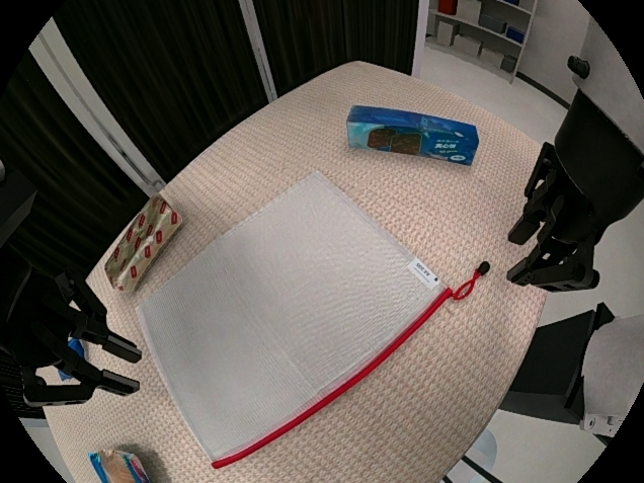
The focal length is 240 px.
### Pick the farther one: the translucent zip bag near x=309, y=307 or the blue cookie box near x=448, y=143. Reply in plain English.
Between the translucent zip bag near x=309, y=307 and the blue cookie box near x=448, y=143, the one lying at greater depth is the blue cookie box.

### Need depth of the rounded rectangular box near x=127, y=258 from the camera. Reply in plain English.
The rounded rectangular box near x=127, y=258 lies at roughly 24.7cm from the camera.

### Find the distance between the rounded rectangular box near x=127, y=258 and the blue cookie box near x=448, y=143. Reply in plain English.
The segment joining the rounded rectangular box near x=127, y=258 and the blue cookie box near x=448, y=143 has a length of 46.7cm.

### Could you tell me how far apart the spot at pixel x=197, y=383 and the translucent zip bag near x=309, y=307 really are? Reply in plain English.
The distance separating the spot at pixel x=197, y=383 and the translucent zip bag near x=309, y=307 is roughly 15.8cm.

